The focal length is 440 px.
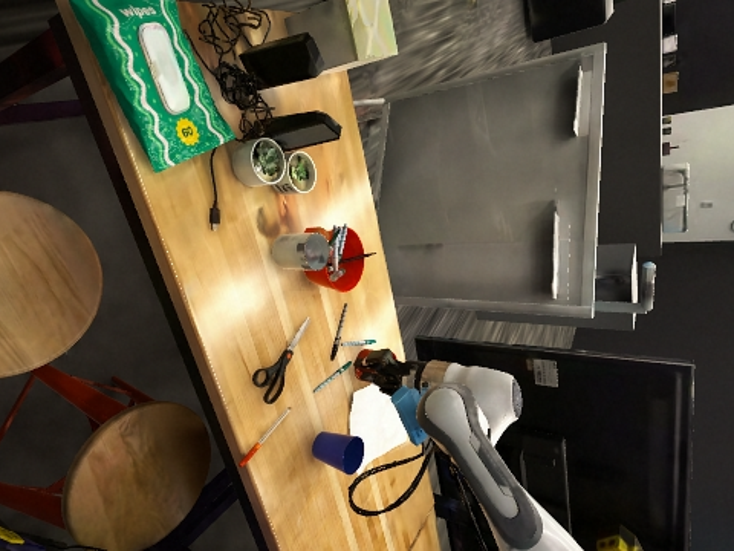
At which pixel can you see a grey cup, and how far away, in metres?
(314,254), 0.894 metres

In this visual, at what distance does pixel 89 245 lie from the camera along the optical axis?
89.9 cm

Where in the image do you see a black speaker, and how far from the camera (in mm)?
(276,60), 775 mm

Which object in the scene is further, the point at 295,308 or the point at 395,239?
the point at 395,239

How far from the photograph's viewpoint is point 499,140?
212.1 cm

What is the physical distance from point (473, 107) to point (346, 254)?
1.572 m

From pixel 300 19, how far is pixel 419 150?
157.3 centimetres

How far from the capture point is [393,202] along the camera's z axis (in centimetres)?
241.5

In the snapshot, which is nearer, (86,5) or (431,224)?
(86,5)

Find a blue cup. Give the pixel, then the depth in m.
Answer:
(341,452), 0.932 m

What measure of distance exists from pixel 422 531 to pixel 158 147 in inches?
54.53

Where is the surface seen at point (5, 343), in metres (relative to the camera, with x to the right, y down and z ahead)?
(-0.638, 0.120, 0.791)

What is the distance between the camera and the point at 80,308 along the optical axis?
34.94 inches

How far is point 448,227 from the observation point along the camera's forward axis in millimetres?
2198

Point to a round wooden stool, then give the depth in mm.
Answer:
[2,299], 787 mm

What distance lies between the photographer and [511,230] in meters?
2.013

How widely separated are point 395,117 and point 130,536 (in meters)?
2.229

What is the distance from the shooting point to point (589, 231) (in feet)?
5.961

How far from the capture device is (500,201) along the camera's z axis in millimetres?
2065

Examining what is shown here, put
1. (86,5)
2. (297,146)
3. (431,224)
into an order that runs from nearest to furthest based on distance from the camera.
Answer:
(86,5) < (297,146) < (431,224)

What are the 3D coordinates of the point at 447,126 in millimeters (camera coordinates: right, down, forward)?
(422, -779, 2301)
